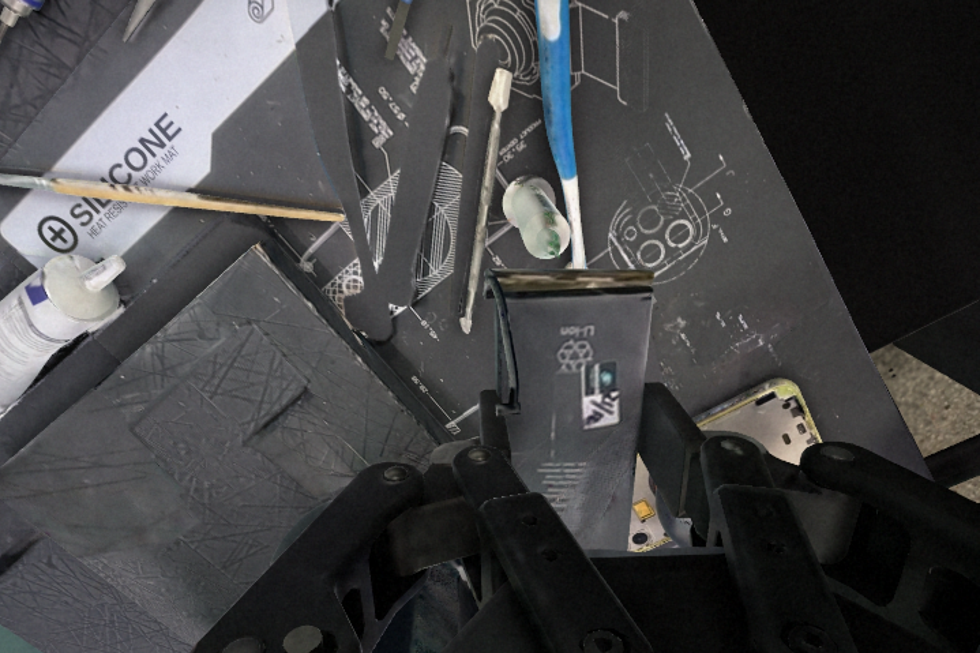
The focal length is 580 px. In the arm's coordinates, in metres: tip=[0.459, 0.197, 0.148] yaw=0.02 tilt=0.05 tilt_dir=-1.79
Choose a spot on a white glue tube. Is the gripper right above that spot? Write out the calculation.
White glue tube: at (4, 360)
Where the gripper would land: (524, 270)
Offset right in the picture ≈ -0.286 m
Offset up in the picture ≈ -0.031 m
Picture right, in the arm's axes = (cos(yaw), sin(yaw)) = (cos(0.02), sin(0.02)) = (1.000, 0.020)
Picture up, in the arm's axes = (-sin(yaw), cos(yaw)) = (-0.020, 1.000)
Move = offset right × picture right + offset up × picture up = -0.286 × (1.000, 0.020) + (-0.031) × (-0.020, 1.000) = (-0.285, -0.037) m
New position = tip + move = (0.459, 0.197) + (-0.285, -0.037) = (0.174, 0.160) m
Length of the move = √((-0.285)² + (-0.037)²) = 0.287 m
Lined up (within 0.02 m)? 0.287 ≥ 0.02, so no
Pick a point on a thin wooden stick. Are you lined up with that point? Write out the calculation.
Thin wooden stick: at (86, 186)
Where the gripper would land: (524, 270)
Offset right in the picture ≈ -0.220 m
Offset up in the picture ≈ 0.054 m
Picture right, in the arm's axes = (cos(yaw), sin(yaw)) = (cos(0.02), sin(0.02)) = (1.000, 0.020)
Picture up, in the arm's axes = (-sin(yaw), cos(yaw)) = (-0.020, 1.000)
Move = offset right × picture right + offset up × picture up = -0.220 × (1.000, 0.020) + 0.054 × (-0.020, 1.000) = (-0.221, 0.050) m
New position = tip + move = (0.459, 0.197) + (-0.221, 0.050) = (0.238, 0.247) m
Length of the move = √((-0.221)² + 0.050²) = 0.227 m
Lined up (within 0.02 m)? 0.227 ≥ 0.02, so no
